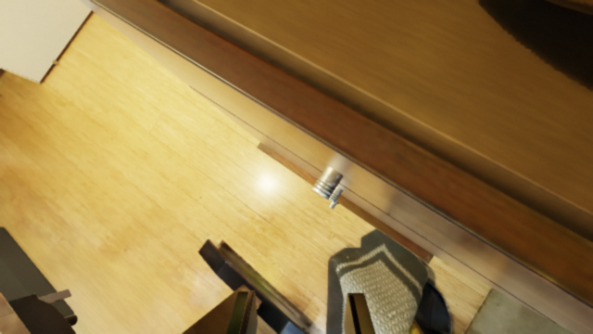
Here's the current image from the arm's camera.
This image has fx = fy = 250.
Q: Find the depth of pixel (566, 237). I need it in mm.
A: Approximately 69 mm.
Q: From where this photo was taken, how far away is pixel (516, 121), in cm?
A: Approximately 6.6 cm.
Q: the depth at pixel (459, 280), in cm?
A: Approximately 101.5 cm.
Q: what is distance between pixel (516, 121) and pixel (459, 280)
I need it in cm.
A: Approximately 122.5 cm.
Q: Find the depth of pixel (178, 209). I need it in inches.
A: Approximately 50.8 in.
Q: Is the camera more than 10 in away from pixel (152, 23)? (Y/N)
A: N.
